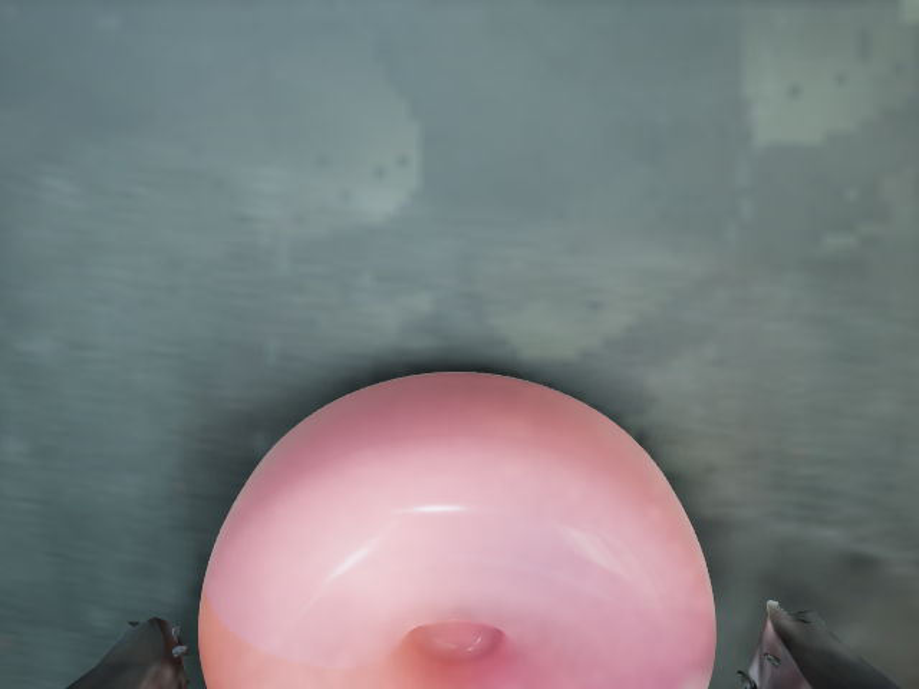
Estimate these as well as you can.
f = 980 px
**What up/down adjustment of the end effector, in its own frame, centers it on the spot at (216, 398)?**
2.8 cm up

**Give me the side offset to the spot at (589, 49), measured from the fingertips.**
1.2 cm right

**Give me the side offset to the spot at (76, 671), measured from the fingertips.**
5.5 cm left

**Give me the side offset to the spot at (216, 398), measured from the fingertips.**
3.0 cm left

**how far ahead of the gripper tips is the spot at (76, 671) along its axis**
1.1 cm

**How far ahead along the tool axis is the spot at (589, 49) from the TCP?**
1.0 cm

